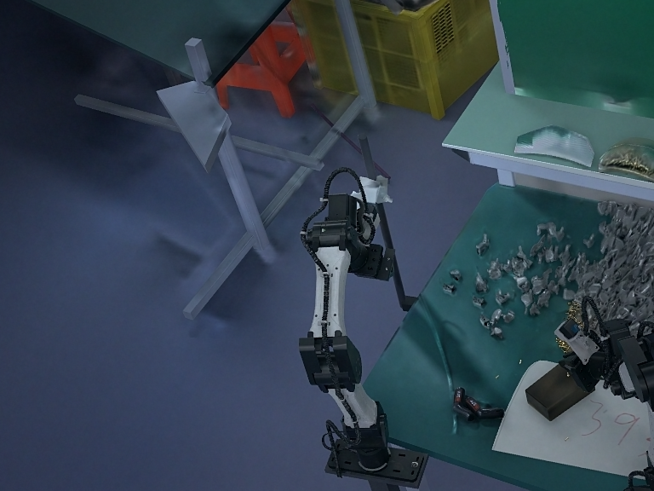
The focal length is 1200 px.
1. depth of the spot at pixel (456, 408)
The spot at pixel (456, 408) sits about 8.6 feet away.
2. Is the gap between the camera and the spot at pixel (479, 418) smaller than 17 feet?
Yep.
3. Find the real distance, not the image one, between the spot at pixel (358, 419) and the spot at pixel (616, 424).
Roughly 1.8 feet.
